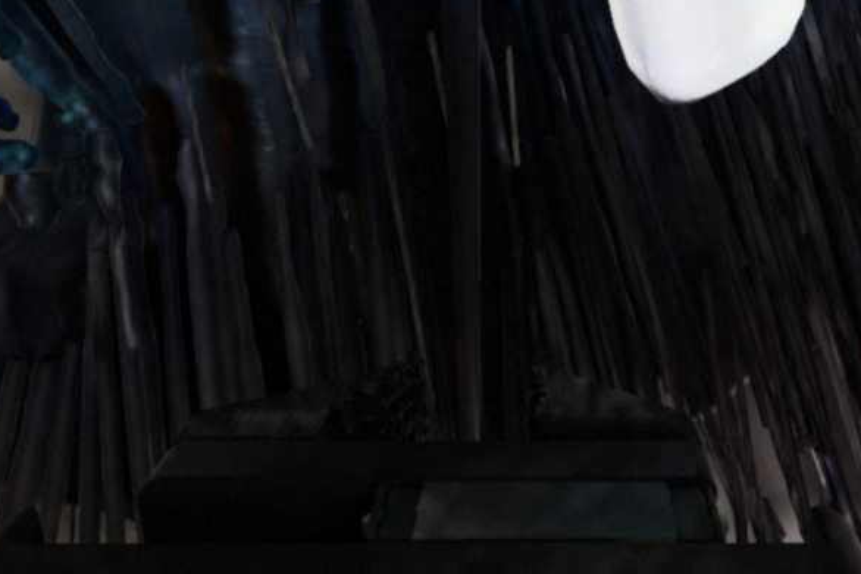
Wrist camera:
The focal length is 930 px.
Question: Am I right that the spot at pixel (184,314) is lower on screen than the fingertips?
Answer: No.

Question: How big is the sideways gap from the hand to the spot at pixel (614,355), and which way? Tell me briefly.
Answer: 3.2 centimeters to the right, approximately.

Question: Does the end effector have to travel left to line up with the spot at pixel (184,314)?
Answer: Yes.

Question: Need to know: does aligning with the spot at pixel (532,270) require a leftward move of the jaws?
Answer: No.

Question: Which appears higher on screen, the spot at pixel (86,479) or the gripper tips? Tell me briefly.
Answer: The gripper tips are higher in the shot.

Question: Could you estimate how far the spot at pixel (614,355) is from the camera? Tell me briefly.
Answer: Close to 23.5 centimeters.

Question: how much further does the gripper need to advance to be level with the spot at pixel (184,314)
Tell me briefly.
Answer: Estimated 3.1 centimeters.

